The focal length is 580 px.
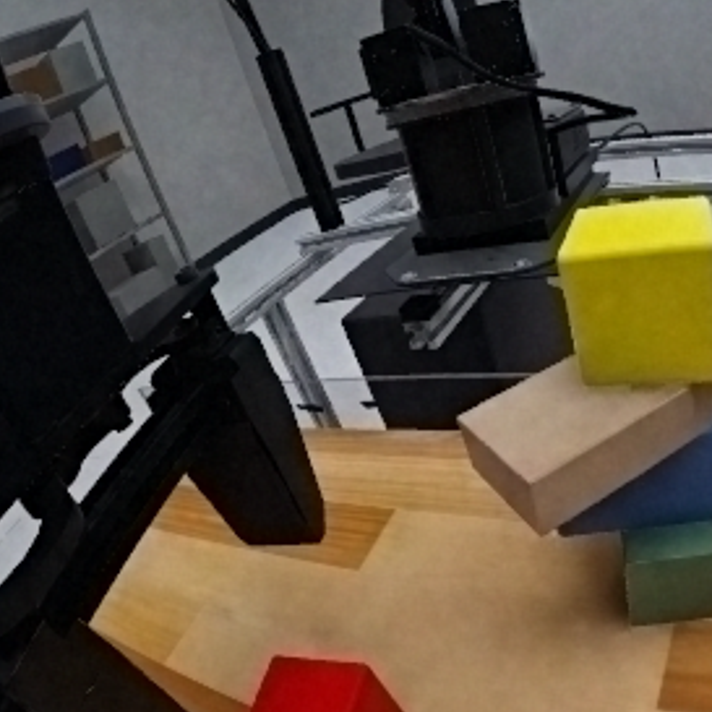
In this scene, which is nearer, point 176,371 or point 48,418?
point 48,418

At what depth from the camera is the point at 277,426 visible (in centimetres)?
12.6

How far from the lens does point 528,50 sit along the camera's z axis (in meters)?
0.287

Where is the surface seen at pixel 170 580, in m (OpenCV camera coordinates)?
(-0.083, 0.091, 0.229)

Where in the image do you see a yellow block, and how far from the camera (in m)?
(622, 329), 0.099 m

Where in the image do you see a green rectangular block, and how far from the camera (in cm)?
(668,567), 11.4 cm

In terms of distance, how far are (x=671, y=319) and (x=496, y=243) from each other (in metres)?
0.251

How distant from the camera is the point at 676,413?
0.325 ft

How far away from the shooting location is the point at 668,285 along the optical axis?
0.296ft

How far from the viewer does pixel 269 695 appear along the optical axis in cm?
12.5

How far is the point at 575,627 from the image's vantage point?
13.8 centimetres

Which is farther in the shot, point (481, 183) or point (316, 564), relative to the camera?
point (481, 183)

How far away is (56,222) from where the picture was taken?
3.30 inches

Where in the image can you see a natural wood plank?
(588, 457)

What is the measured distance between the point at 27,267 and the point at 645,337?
10.4cm

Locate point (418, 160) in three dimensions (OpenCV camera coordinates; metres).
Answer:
(0.032, -0.114, 0.323)

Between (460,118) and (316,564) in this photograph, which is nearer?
(316,564)

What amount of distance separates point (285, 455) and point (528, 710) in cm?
8.9

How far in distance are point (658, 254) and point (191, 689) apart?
0.189 metres

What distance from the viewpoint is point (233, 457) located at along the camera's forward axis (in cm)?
12.3
